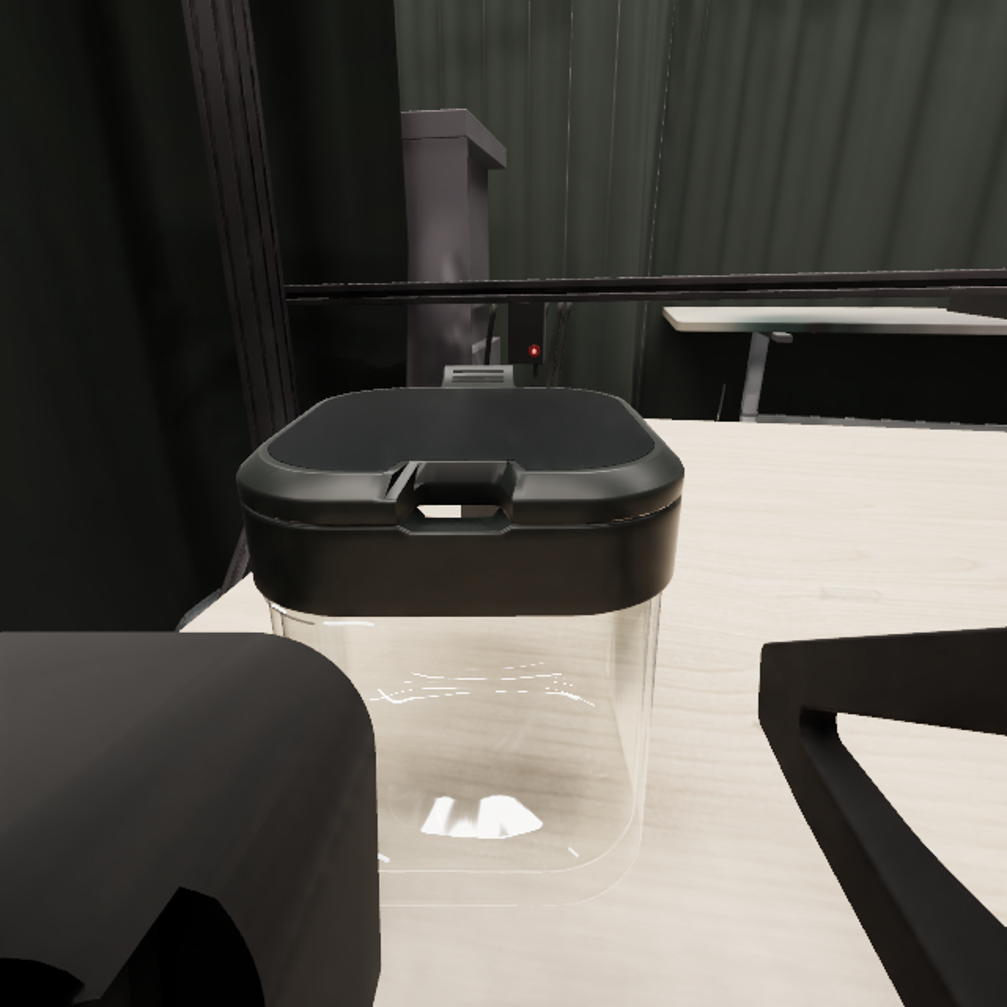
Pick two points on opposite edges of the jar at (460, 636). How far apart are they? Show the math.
Actual span ≈ 12.3 cm
Edge pixels: (460, 365), (460, 905)
Span in pixels = 905 - 365 = 540 px
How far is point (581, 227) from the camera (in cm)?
177.2
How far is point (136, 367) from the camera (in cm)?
123.9
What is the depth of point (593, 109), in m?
1.661
